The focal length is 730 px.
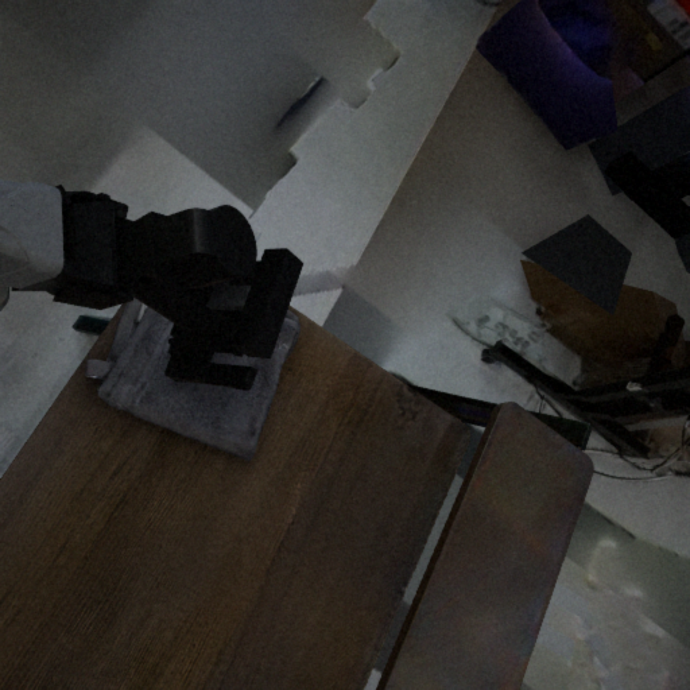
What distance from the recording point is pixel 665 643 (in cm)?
189.4

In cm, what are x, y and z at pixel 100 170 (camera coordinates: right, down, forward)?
(-51.2, -36.6, 152.4)

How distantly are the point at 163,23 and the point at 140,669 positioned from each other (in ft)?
4.669

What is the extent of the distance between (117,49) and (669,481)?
1.784 metres

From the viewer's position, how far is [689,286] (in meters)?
2.212

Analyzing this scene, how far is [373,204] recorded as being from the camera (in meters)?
1.794

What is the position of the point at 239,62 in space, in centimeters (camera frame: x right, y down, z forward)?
(-25.0, -66.6, 171.6)

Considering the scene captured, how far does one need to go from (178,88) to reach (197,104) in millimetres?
53

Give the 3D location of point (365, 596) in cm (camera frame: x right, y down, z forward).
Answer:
(2.4, 28.7, 83.2)

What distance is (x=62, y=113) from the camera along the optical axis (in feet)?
4.971

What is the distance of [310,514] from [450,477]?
19.4cm

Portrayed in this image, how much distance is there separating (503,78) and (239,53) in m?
0.782

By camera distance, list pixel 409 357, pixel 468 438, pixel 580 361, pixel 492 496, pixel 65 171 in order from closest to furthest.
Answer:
pixel 492 496 < pixel 468 438 < pixel 65 171 < pixel 409 357 < pixel 580 361

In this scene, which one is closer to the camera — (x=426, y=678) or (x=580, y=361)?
(x=426, y=678)

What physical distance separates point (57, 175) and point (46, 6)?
0.384m

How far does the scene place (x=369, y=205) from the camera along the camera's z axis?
1.788 meters

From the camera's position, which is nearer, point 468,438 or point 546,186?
point 468,438

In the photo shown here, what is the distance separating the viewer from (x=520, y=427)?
2.664 ft

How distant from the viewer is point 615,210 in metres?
2.144

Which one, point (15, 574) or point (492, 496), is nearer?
point (15, 574)

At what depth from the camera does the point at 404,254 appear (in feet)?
5.912

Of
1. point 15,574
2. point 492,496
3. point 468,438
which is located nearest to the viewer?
point 15,574

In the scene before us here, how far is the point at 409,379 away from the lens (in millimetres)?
1734
